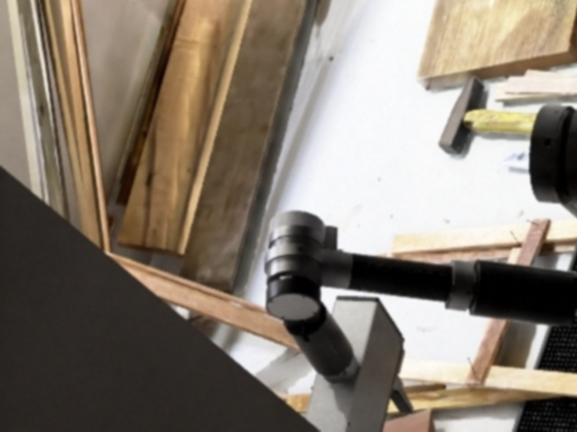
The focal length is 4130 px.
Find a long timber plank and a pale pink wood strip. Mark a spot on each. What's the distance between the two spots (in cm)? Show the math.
Long timber plank: pixel (219, 197), depth ~ 447.1 cm
Pale pink wood strip: pixel (576, 85), depth ~ 430.1 cm
Offset in the image plane ~ 40.3 cm
Depth offset = 447.1 - 430.1 = 17.0 cm
Straight-line distance = sqrt(offset in the image plane**2 + depth offset**2) = sqrt(40.3**2 + 17.0**2) = 43.7 cm
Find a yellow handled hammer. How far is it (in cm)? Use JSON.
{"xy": [473, 92], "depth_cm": 437.9}
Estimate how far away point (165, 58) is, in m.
4.578
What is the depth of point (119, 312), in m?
3.431
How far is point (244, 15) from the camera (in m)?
4.593
